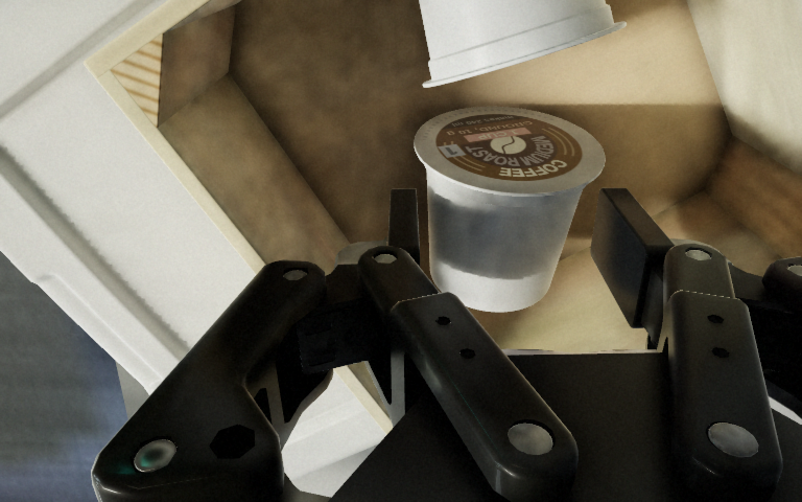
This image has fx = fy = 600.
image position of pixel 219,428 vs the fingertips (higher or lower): lower
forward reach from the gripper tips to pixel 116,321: 0.8 inches
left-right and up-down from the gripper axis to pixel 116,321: left by 5.2 inches; down by 2.0 inches
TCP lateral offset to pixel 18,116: left by 5.8 inches
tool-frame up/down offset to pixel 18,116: up by 0.9 inches
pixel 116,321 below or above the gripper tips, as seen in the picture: below
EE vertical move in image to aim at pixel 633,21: up
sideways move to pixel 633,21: right by 1.4 inches
